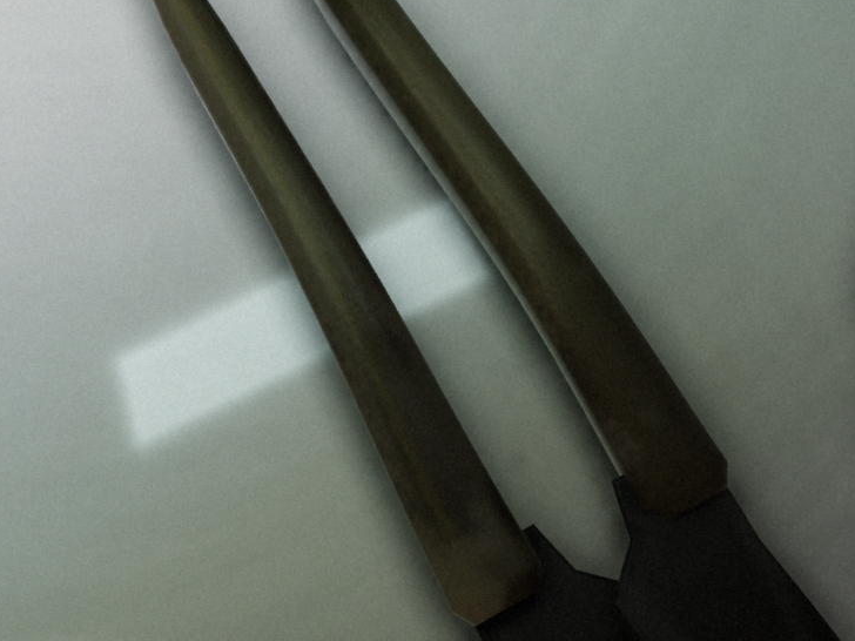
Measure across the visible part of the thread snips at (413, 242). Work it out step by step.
Actual size ≈ 1.8 cm
Edges: (310, 307), (526, 172)
Size in the image = sqrt((526 - 310)^2 + (307 - 172)^2) = 255 px
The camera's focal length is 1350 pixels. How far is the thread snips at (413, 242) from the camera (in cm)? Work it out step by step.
Depth = focal length * actual size / size in the image = 1350 * 1.8 / 255 = 9.5 cm
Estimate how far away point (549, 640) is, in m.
0.090
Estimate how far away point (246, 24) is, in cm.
10.9
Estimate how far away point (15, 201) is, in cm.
10.4
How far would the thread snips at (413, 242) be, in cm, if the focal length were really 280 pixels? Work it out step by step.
Depth = focal length * actual size / size in the image = 280 * 1.8 / 255 = 2.0 cm
